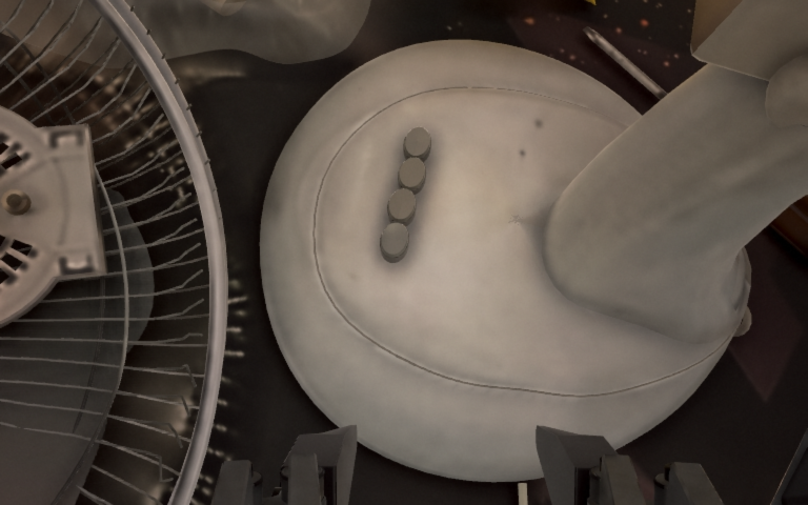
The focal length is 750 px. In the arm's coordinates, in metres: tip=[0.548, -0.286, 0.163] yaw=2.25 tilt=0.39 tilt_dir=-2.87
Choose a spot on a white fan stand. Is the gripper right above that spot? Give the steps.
White fan stand: pixel (433, 288)
Going straight down, the gripper lands at: (395, 445)
Gap right in the picture ≈ 0.013 m
Gap up in the picture ≈ 0.068 m
Picture right, in the arm's axes = (cos(yaw), sin(yaw)) = (cos(2.25), sin(2.25)) = (-0.628, 0.778)
Picture up, in the arm's axes = (-sin(yaw), cos(yaw)) = (-0.778, -0.628)
Move = gap right × picture right + gap up × picture up = 0.013 × (-0.628, 0.778) + 0.068 × (-0.778, -0.628) = (-0.061, -0.033) m
New position = tip + move = (0.548, -0.286) + (-0.061, -0.033) = (0.487, -0.319) m
Length of the move = √((-0.061)² + (-0.033)²) = 0.069 m
Lined up (within 0.02 m)? 0.069 ≥ 0.02, so no
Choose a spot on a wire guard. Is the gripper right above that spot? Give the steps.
Wire guard: pixel (86, 452)
Going straight down, the gripper lands at: (395, 445)
Gap right in the picture ≈ -0.129 m
Gap up in the picture ≈ -0.005 m
Picture right, in the arm's axes = (cos(yaw), sin(yaw)) = (cos(2.25), sin(2.25)) = (-0.628, 0.778)
Picture up, in the arm's axes = (-sin(yaw), cos(yaw)) = (-0.778, -0.628)
Move = gap right × picture right + gap up × picture up = -0.129 × (-0.628, 0.778) + (-0.005) × (-0.778, -0.628) = (0.085, -0.097) m
New position = tip + move = (0.548, -0.286) + (0.085, -0.097) = (0.633, -0.383) m
Length of the move = √(0.085² + (-0.097)²) = 0.129 m
Lined up (within 0.02 m)? 0.129 ≥ 0.02, so no
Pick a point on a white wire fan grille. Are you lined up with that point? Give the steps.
White wire fan grille: pixel (114, 22)
Going straight down, the gripper lands at: (395, 445)
Gap right in the picture ≈ -0.125 m
Gap up in the picture ≈ 0.162 m
Picture right, in the arm's axes = (cos(yaw), sin(yaw)) = (cos(2.25), sin(2.25)) = (-0.628, 0.778)
Picture up, in the arm's axes = (-sin(yaw), cos(yaw)) = (-0.778, -0.628)
Move = gap right × picture right + gap up × picture up = -0.125 × (-0.628, 0.778) + 0.162 × (-0.778, -0.628) = (-0.048, -0.199) m
New position = tip + move = (0.548, -0.286) + (-0.048, -0.199) = (0.500, -0.485) m
Length of the move = √((-0.048)² + (-0.199)²) = 0.205 m
Lined up (within 0.02 m)? 0.205 ≥ 0.02, so no
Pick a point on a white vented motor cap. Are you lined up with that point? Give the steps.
White vented motor cap: pixel (33, 193)
Going straight down, the gripper lands at: (395, 445)
Gap right in the picture ≈ -0.160 m
Gap up in the picture ≈ 0.101 m
Picture right, in the arm's axes = (cos(yaw), sin(yaw)) = (cos(2.25), sin(2.25)) = (-0.628, 0.778)
Picture up, in the arm's axes = (-sin(yaw), cos(yaw)) = (-0.778, -0.628)
Move = gap right × picture right + gap up × picture up = -0.160 × (-0.628, 0.778) + 0.101 × (-0.778, -0.628) = (0.022, -0.188) m
New position = tip + move = (0.548, -0.286) + (0.022, -0.188) = (0.570, -0.474) m
Length of the move = √(0.022² + (-0.188)²) = 0.189 m
Lined up (within 0.02 m)? 0.189 ≥ 0.02, so no
